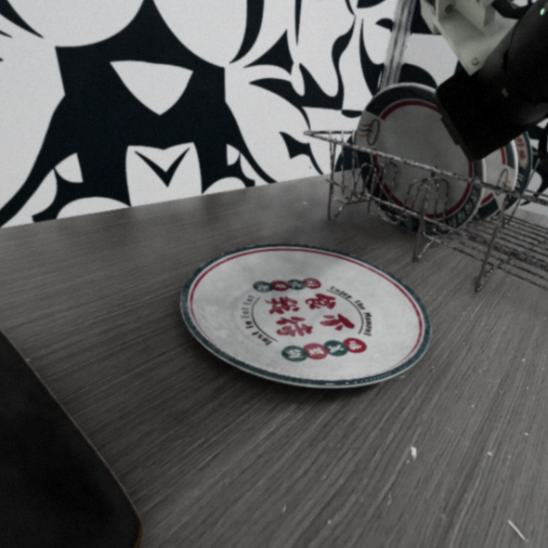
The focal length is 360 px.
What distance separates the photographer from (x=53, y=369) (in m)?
0.24

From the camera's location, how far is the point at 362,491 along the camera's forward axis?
0.583 feet

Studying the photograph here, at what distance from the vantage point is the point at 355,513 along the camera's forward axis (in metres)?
0.17

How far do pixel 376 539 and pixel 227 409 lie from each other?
10.6cm

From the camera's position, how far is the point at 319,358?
0.26 m

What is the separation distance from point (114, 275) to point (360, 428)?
0.845 feet

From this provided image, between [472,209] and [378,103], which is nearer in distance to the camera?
[472,209]

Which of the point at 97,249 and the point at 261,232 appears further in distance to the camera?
the point at 261,232

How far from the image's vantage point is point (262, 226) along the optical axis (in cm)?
49.0

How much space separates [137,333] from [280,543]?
0.18 m

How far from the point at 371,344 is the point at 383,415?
6.4 cm

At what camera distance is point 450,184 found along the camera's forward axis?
17.47 inches

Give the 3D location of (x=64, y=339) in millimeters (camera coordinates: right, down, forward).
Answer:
(-146, 47, 266)

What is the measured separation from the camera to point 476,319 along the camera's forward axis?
0.33m

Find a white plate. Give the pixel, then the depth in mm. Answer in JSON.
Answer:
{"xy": [278, 315], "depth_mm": 300}

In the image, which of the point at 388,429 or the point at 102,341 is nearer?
the point at 388,429

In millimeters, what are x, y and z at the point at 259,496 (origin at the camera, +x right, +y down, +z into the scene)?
(-7, 110, 174)

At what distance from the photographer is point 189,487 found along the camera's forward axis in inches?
6.98
